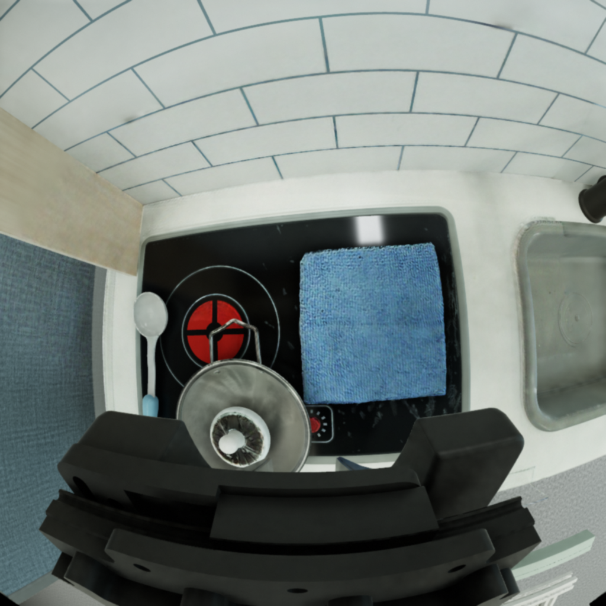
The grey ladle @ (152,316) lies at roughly 23.8 cm from the camera.
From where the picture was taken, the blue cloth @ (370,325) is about 20.4 cm away.
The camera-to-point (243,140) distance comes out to 18.6 cm.
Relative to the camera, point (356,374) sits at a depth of 20.1 cm.
